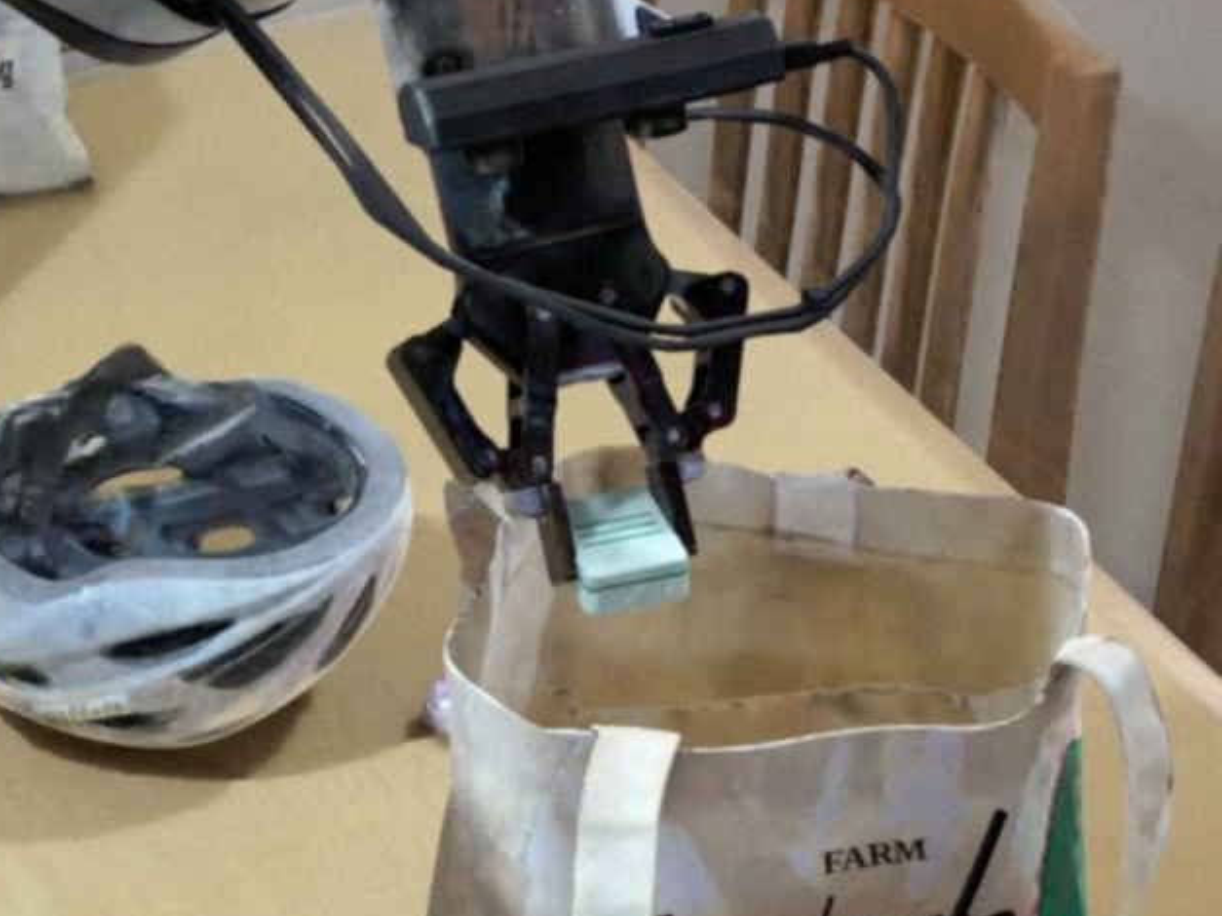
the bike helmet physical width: 0.7 feet.
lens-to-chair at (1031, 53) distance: 9.3 feet.
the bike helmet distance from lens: 7.7 feet.
